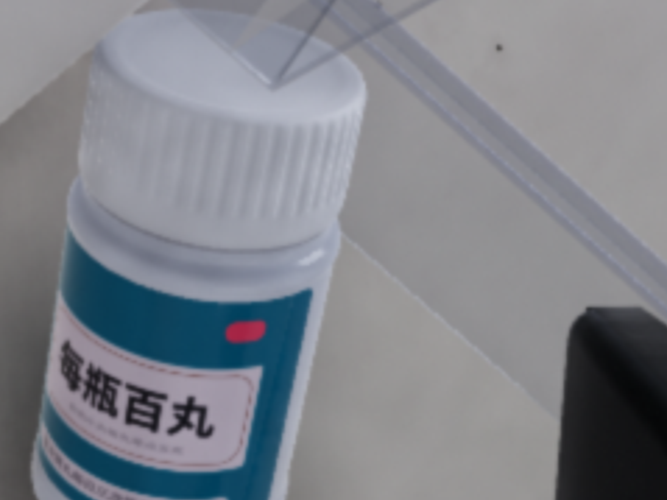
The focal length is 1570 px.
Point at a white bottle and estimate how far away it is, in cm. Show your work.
Pixel: (174, 400)
Edge pixels: (47, 360), (302, 405)
Span in the image = sqrt((302 - 47)^2 + (405 - 360)^2) = 259 px
True span ≈ 3.5 cm
Depth = focal length * true span / span in the image = 1570 * 3.5 / 259 = 21.2 cm
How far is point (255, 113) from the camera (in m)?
0.190
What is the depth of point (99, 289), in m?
0.202
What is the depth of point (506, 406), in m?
0.280
